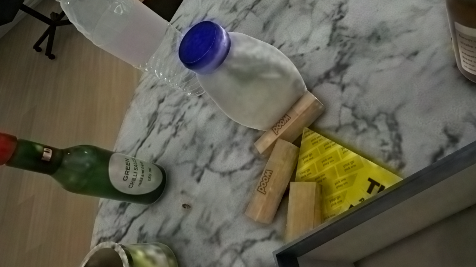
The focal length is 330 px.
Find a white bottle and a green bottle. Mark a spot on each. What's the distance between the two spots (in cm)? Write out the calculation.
White bottle: at (264, 76), depth ≈ 27.6 cm
Green bottle: at (72, 162), depth ≈ 31.4 cm
Gap across the image ≈ 20.0 cm
Depth gap = 31.4 − 27.6 = 3.8 cm
Total distance = √(gap across the image² + depth gap²) = √(20.0² + 3.8²) = 20.4 cm
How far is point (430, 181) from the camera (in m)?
0.16
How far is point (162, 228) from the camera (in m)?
0.37
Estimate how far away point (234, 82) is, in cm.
26.0
